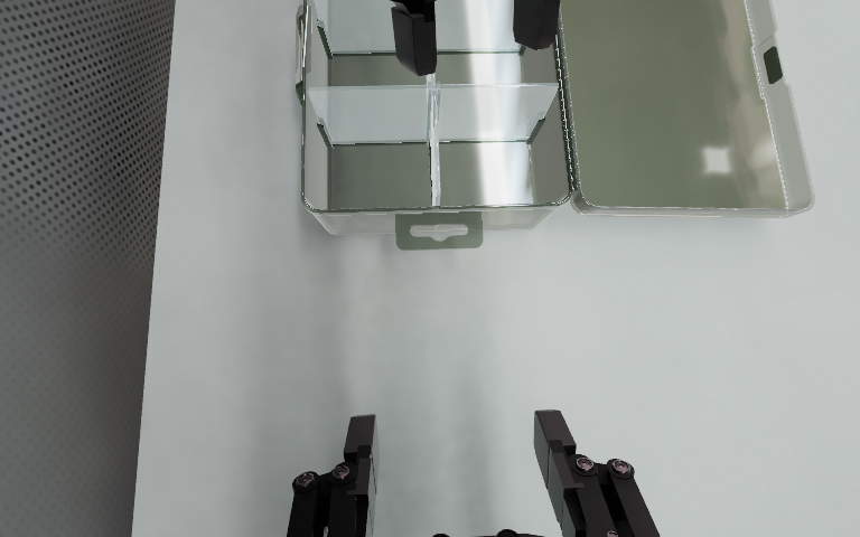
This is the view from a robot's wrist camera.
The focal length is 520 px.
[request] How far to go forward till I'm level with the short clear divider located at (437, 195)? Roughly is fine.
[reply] I'd say 7 centimeters.
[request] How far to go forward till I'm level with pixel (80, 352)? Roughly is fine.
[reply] I'd say 9 centimeters.
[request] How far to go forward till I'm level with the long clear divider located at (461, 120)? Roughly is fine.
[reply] I'd say 12 centimeters.
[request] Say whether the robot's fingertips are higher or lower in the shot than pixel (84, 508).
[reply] The robot's fingertips are higher in the shot.
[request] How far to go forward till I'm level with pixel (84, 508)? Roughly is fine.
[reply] I'd say 5 centimeters.
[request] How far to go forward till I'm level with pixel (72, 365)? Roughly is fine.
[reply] I'd say 8 centimeters.
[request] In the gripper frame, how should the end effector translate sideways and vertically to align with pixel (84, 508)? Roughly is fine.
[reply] The in-plane displacement from the gripper axis to pixel (84, 508) amounts to 17 centimeters left and 8 centimeters down.
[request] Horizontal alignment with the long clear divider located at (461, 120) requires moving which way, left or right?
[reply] I'd say right.
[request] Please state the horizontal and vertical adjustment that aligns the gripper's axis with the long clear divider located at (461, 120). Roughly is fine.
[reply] It's 1 centimeter right and 9 centimeters up in the gripper's frame.
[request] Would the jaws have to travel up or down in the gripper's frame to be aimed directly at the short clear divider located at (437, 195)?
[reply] For pointing at the short clear divider located at (437, 195), the required vertical shift in gripper coordinates is up.
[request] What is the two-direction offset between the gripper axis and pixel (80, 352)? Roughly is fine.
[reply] The in-plane displacement from the gripper axis to pixel (80, 352) amounts to 18 centimeters left and 2 centimeters down.
